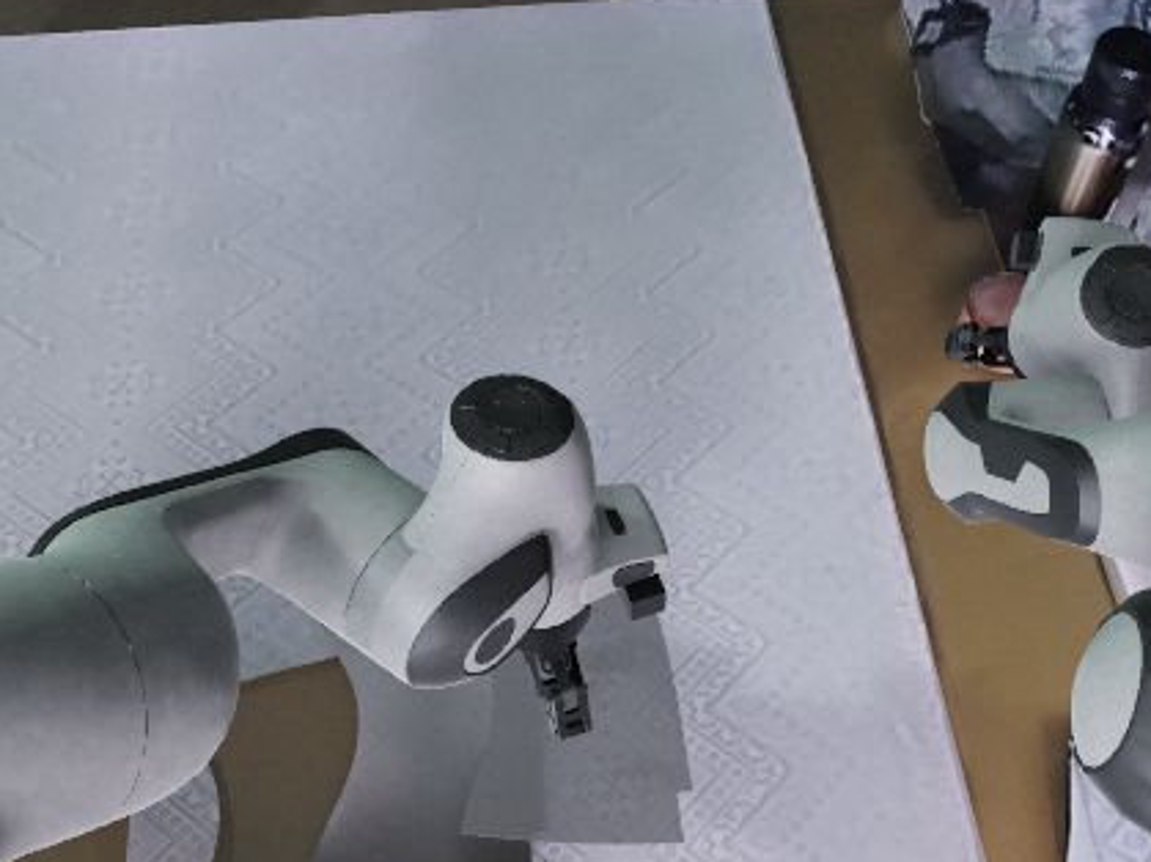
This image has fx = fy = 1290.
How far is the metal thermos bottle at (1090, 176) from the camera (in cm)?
115.5
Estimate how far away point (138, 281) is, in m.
1.25
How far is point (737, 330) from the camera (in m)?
1.23
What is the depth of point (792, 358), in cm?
121.2
